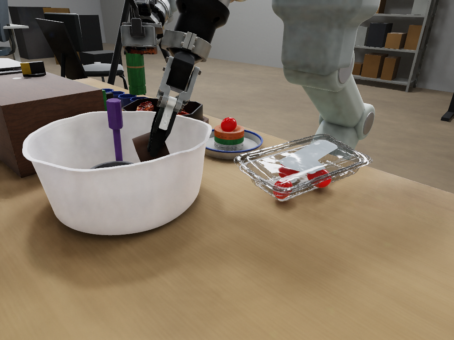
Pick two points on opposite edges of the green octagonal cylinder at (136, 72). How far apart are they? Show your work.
Real span ≈ 4.1 cm
Edges: (127, 74), (144, 72)
Span in the image = √((144 - 127)² + (74 - 72)²) = 17 px
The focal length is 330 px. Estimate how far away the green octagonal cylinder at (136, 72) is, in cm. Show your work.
Depth = focal length · real span / span in the image = 330 · 4.1 / 17 = 79.6 cm
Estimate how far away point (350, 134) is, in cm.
137.7
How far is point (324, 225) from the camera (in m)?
0.413
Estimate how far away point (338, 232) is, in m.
0.401
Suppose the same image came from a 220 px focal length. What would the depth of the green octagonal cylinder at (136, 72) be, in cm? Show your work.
Depth = focal length · real span / span in the image = 220 · 4.1 / 17 = 53.1 cm
